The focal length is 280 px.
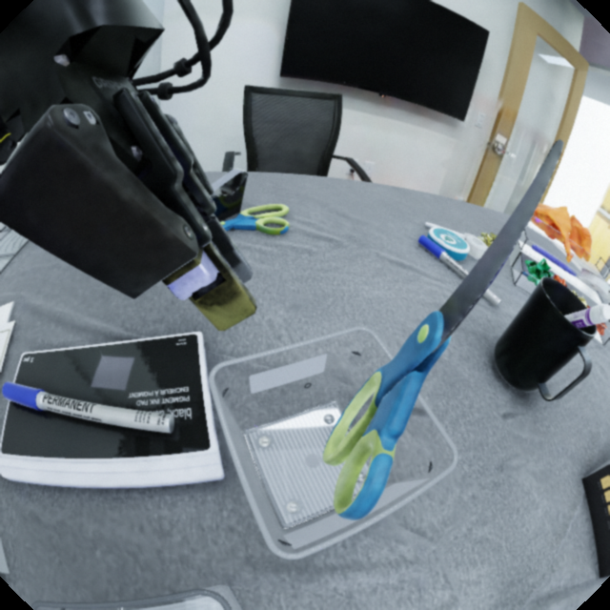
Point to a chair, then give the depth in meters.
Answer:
(300, 126), 1.088 meters

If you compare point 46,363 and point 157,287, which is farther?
point 157,287

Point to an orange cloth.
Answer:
(566, 222)

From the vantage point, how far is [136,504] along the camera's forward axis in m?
0.131

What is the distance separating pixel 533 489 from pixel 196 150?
1989mm

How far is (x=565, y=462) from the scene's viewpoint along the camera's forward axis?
17.0 centimetres

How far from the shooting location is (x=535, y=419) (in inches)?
8.28

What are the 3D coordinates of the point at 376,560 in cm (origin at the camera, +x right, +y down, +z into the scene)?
(4.7, 16.8, 12.6)

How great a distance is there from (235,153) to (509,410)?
4.089ft

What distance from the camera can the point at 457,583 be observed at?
10.6cm

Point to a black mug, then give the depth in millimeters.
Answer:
[536, 359], 201 millimeters

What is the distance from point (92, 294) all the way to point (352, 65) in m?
1.675

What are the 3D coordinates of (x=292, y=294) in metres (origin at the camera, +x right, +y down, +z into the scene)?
(-0.014, -0.011, 0.301)

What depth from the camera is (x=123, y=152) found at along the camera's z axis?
66 millimetres

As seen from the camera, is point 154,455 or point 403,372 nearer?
point 403,372

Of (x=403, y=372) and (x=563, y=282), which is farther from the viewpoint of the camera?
(x=563, y=282)

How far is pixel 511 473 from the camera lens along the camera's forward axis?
17.0cm

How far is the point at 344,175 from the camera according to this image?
1775 mm

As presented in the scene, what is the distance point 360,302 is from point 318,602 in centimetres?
28.1

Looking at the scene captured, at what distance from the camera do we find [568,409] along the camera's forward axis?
0.708 ft
